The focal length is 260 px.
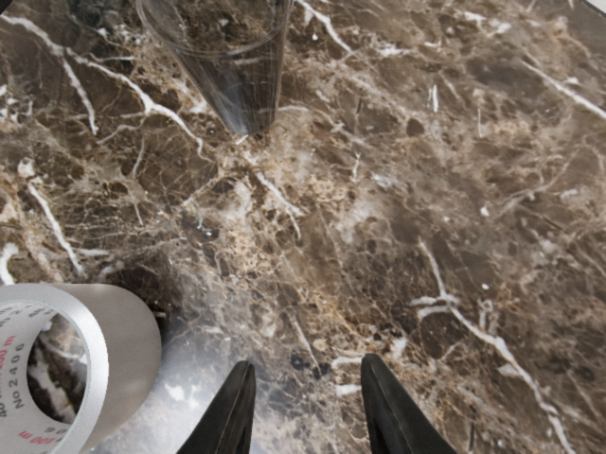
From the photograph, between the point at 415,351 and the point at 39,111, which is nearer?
the point at 415,351

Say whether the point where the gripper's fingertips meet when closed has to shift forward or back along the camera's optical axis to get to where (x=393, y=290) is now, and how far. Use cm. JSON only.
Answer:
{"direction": "forward", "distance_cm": 9.1}

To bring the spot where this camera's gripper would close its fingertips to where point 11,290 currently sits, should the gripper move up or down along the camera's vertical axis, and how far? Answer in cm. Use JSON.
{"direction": "up", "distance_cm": 2.0}

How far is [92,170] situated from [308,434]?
0.243 m

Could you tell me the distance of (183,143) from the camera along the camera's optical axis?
0.207 meters

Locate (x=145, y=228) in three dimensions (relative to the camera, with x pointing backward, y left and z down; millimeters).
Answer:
(-190, 116, 1)

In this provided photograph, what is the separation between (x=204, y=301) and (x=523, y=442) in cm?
22.6

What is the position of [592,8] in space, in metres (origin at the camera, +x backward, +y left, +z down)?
(-0.249, -0.277, -0.210)

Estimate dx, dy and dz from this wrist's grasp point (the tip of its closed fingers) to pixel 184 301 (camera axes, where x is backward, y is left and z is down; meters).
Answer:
(-0.086, 0.084, -0.001)

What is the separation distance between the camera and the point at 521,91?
226 millimetres

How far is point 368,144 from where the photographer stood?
8.28 inches

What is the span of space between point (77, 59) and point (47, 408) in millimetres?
266

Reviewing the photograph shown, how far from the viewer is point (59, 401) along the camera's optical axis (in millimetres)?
164

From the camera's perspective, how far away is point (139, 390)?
15.1 centimetres

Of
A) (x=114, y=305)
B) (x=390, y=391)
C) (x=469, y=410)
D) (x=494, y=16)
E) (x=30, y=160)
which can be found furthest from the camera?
(x=494, y=16)

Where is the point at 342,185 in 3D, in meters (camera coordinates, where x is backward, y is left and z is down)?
(-0.202, -0.031, -0.032)

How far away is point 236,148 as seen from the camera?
0.678 feet

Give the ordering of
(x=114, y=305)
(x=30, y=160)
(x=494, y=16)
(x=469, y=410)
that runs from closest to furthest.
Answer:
(x=114, y=305) < (x=469, y=410) < (x=30, y=160) < (x=494, y=16)

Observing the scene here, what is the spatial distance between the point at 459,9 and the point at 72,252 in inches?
15.27

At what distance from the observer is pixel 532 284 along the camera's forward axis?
7.41 inches

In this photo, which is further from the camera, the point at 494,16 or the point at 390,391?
the point at 494,16

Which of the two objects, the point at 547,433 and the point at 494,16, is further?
the point at 494,16

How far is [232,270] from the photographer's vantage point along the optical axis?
0.185 metres

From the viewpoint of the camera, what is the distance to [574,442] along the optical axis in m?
0.166

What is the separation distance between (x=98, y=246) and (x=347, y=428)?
0.210 metres

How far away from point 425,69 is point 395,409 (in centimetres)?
26.0

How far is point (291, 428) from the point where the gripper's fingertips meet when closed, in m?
0.103
